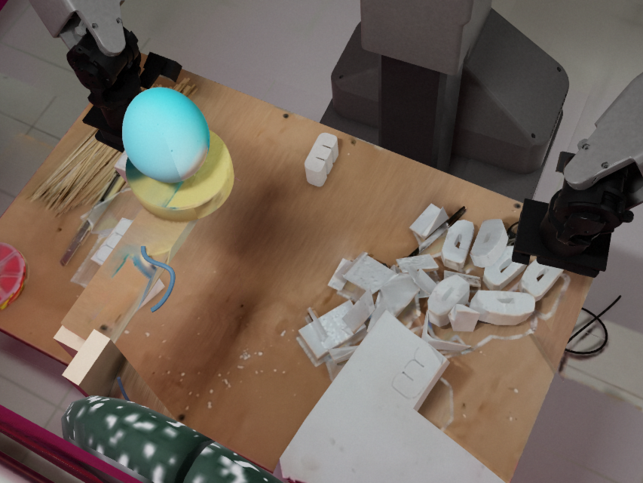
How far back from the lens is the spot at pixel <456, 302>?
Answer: 109.9 centimetres.
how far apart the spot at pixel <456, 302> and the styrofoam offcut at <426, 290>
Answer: 4.5 centimetres.
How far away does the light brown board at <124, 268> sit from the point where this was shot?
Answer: 81.1 centimetres.
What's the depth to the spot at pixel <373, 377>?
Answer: 103.7 centimetres.
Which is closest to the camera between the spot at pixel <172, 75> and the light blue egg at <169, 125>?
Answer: The light blue egg at <169, 125>.
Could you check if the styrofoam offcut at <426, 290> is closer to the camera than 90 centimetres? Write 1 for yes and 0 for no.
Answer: 0
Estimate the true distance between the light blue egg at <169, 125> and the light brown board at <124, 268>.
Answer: 16.7 centimetres.
